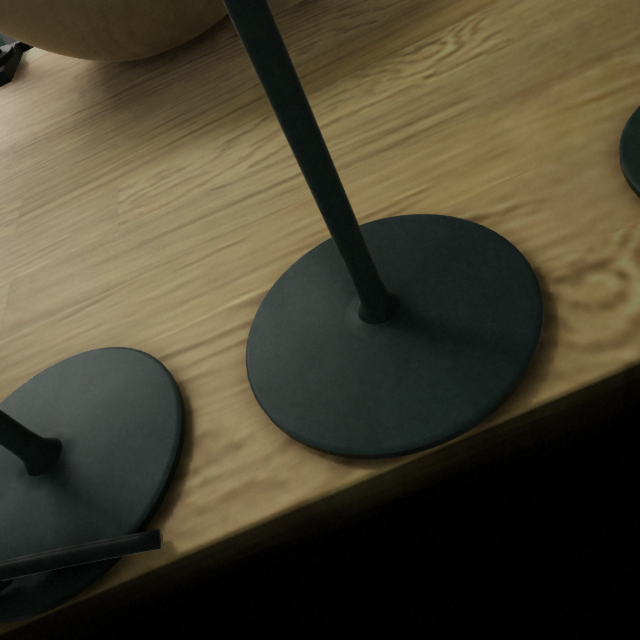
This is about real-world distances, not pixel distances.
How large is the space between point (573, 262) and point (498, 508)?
3.87 inches

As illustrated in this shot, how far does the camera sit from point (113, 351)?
0.250 meters

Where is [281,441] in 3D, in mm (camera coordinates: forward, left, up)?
(198, 13, -42)

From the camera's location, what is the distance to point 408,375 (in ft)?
0.618

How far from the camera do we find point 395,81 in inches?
12.83

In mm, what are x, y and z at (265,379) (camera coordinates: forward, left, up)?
(210, 20, -22)

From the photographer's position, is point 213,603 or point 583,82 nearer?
point 213,603

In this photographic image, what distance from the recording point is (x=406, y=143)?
28.4 cm

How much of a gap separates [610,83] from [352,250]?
16.8 centimetres

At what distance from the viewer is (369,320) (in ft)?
0.667

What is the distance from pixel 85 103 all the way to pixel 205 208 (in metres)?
0.244

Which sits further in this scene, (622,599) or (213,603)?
(622,599)

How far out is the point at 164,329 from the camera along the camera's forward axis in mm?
257

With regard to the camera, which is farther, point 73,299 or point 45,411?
point 73,299

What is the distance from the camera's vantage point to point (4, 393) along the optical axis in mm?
267

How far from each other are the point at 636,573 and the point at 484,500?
19.5cm

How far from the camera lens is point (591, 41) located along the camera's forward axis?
0.285 m

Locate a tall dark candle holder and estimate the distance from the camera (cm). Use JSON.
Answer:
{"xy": [380, 338], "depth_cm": 20.0}
